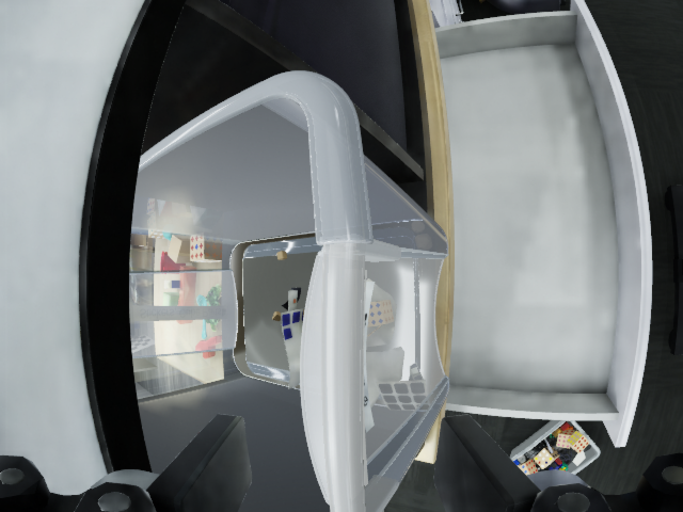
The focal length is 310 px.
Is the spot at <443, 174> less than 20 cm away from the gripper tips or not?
no
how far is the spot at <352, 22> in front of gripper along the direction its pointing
~18.0 cm
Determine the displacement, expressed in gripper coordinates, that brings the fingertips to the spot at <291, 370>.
left: 6.6 cm; down: 7.8 cm; forward: 33.1 cm
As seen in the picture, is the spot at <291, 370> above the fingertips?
yes
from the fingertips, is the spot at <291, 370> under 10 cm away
no
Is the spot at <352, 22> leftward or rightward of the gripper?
right
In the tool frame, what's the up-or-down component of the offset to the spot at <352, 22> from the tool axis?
up: 31.6 cm
